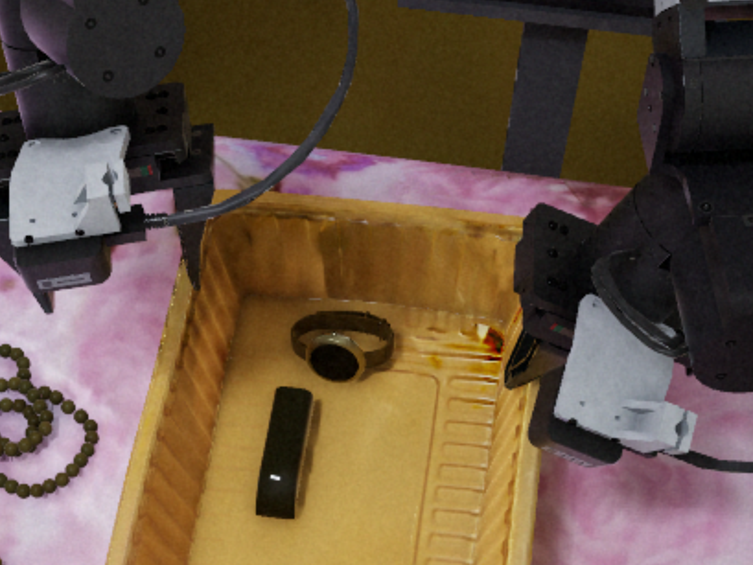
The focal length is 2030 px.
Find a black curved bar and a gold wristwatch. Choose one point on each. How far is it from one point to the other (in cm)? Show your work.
Black curved bar: at (277, 449), depth ≈ 112.0 cm
Gold wristwatch: at (334, 352), depth ≈ 115.1 cm
Offset in the image plane ≈ 6.2 cm
Depth offset = 115.1 − 112.0 = 3.1 cm
Total distance = √(offset in the image plane² + depth offset²) = √(6.2² + 3.1²) = 6.9 cm
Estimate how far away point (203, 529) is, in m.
1.126
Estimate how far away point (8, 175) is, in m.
0.990
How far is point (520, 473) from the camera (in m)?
1.052
